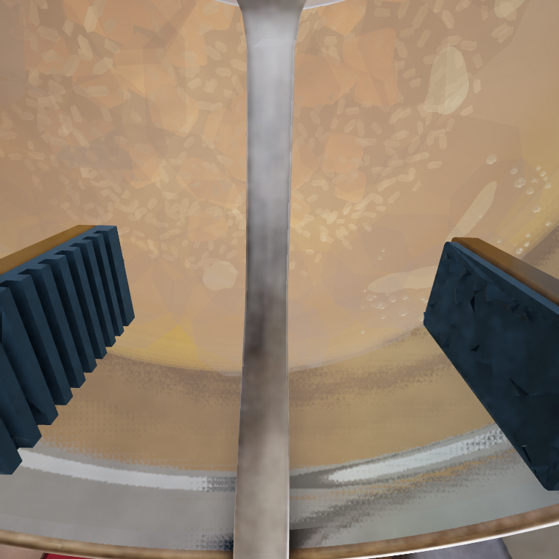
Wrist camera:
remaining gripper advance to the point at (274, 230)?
The point at (274, 230) is 1.6 centimeters ahead.

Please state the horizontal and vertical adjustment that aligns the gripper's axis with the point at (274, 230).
Just 0.1 centimeters to the left and 0.7 centimeters up.

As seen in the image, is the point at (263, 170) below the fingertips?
No.

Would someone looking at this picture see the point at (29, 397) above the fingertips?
No.

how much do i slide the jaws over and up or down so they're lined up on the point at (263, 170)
Move the gripper 0.4 centimeters to the left and 2.3 centimeters up.

